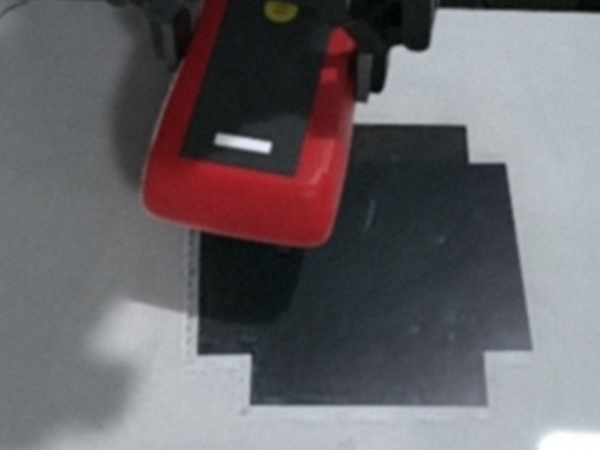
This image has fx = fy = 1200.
Q1. depth from camera for the spot at (45, 351)
Reply in plain English.
A1. That's 0.537 meters.

Q2. Could you work out the distance between the spot at (246, 353) and the spot at (300, 45)? Reply in plain English.
A2. Roughly 0.142 meters in a straight line.

Q3. What's the distance to the spot at (167, 130) from the camera position? Reply in plain English.
A3. Maybe 0.519 meters.

Q4. Which lies at a shorter distance from the camera: the spot at (300, 45) or the spot at (535, 48)? Reply in plain English.
A4. That would be the spot at (300, 45).

Q5. Give me the range from the camera to the spot at (179, 163). Reply in plain English.
A5. 0.511 meters.

Q6. Is the spot at (246, 353) more distant from the camera than 0.25 meters? Answer yes or no.
A6. Yes.

Q7. Estimate the distance from the camera to the spot at (473, 268). Reply in plain English.
A7. Close to 0.574 meters.

Q8. Calculate the distance from the spot at (167, 130) to the spot at (179, 163). Reply in plain English.
A8. Roughly 0.019 meters in a straight line.

